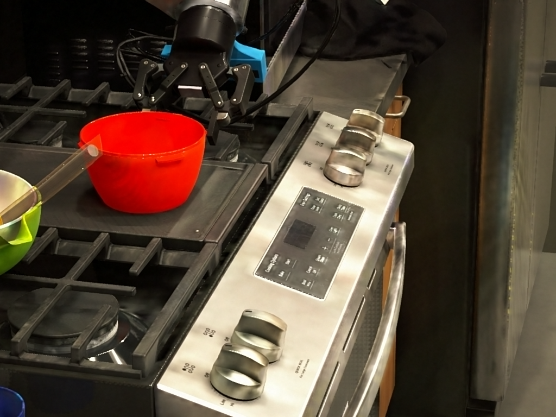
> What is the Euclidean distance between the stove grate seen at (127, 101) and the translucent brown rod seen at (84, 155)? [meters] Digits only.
0.6
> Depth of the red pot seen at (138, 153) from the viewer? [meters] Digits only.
1.7
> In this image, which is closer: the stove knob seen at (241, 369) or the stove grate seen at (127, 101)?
stove knob
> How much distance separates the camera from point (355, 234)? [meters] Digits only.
1.6
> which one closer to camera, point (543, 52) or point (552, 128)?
point (543, 52)
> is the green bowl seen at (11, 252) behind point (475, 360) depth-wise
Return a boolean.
false
